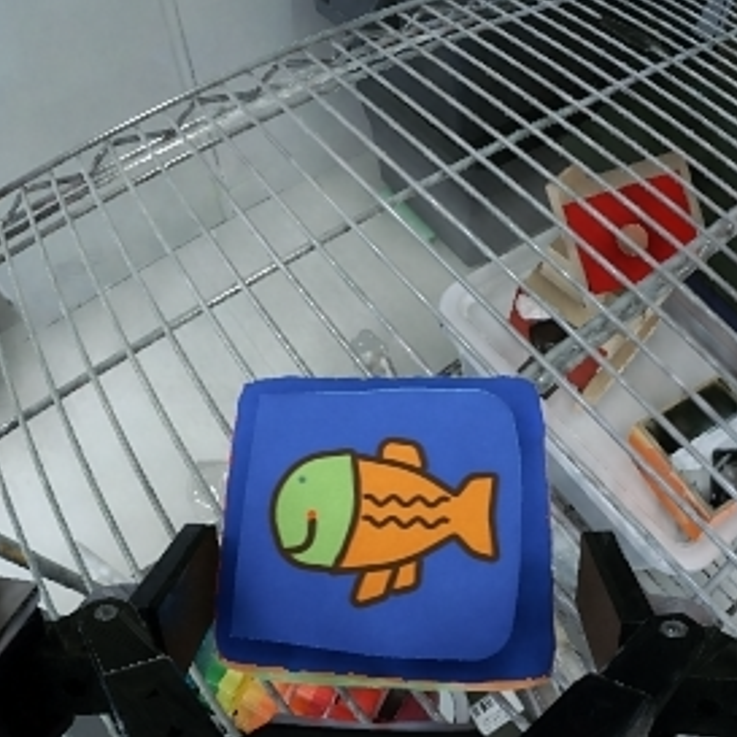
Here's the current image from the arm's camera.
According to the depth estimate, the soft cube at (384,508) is 146 millimeters from the camera.
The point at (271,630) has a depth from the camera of 134 millimeters.
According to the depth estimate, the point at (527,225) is 1163 millimeters from the camera.
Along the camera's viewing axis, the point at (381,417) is 157 millimeters out.
